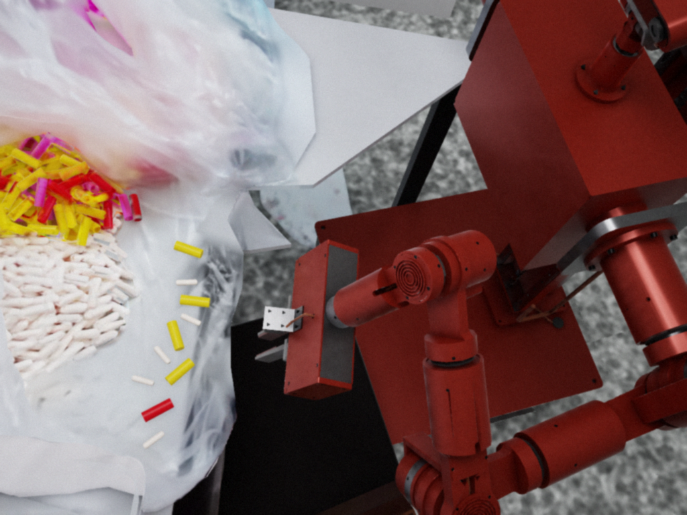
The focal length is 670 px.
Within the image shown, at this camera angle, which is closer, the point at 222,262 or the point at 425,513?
the point at 425,513

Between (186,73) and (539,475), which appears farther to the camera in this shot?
(186,73)

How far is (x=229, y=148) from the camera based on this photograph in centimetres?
111.1

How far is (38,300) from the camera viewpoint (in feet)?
3.231

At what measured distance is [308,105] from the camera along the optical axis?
1.205m

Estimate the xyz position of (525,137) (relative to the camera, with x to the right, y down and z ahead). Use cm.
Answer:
(24.2, -15.9, 89.5)

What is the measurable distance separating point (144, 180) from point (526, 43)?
0.629 m

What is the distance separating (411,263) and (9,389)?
574 mm

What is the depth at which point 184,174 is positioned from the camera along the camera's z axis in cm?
109.5

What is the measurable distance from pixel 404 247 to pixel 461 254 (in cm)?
104.6

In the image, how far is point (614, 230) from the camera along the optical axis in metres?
0.789

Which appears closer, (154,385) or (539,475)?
(539,475)

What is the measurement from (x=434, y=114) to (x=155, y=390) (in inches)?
32.91

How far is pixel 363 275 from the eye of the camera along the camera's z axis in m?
1.626

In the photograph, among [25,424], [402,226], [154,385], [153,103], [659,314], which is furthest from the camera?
[402,226]

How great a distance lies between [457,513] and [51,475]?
0.513 m

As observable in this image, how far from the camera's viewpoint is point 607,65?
0.804 meters

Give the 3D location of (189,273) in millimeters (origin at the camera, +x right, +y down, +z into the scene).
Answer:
(-243, 25, 1063)

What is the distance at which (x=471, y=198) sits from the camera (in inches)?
69.03

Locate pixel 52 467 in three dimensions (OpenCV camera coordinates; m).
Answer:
(-0.359, 0.260, 0.832)

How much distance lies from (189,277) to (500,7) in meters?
0.602

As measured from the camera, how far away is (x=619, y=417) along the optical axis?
811mm

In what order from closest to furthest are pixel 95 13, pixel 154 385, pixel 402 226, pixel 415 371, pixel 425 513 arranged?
1. pixel 425 513
2. pixel 154 385
3. pixel 95 13
4. pixel 415 371
5. pixel 402 226
